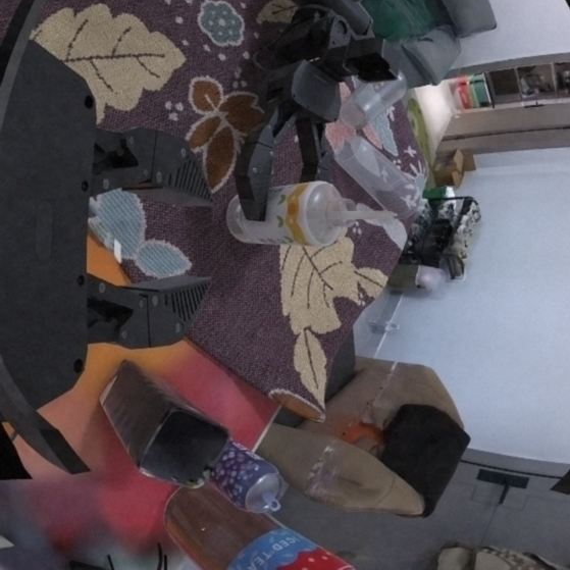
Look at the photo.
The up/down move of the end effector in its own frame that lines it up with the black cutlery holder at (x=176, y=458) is 7.7 in down.
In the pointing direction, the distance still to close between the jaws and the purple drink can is 2.9 in.
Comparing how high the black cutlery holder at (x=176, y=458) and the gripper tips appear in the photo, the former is lower.
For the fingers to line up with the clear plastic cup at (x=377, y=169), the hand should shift 6.3 in to the right.
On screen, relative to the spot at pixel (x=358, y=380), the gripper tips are higher.
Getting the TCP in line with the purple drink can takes 0.7 in to the right and 10.1 in down.
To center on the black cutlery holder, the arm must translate left.
